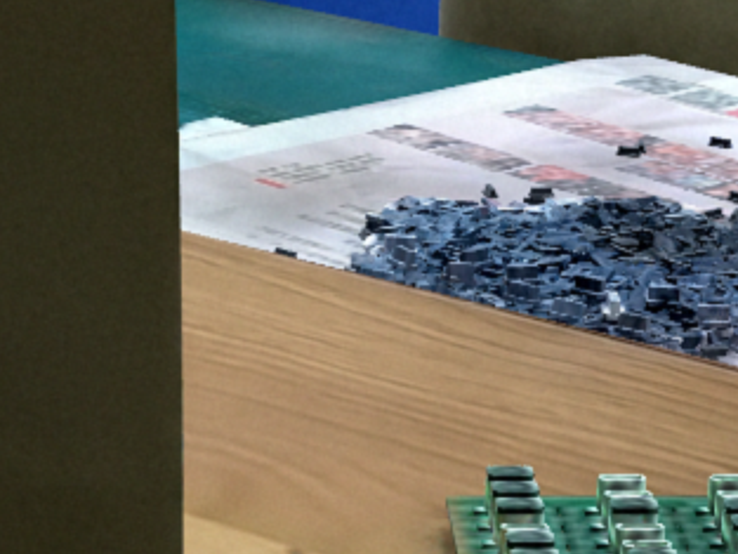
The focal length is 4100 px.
farther target (the surface at column 626, row 222, the surface at column 170, row 449): The surface at column 626, row 222
the surface at column 519, row 253 depth value: 0.879 metres
depth reading for the surface at column 394, row 253: 0.860 metres
distance camera to the surface at column 194, row 36: 1.090 metres
the surface at column 614, row 517 → the surface at column 394, row 253 length: 0.223 metres
the surface at column 220, row 48 z-depth: 1.079 metres
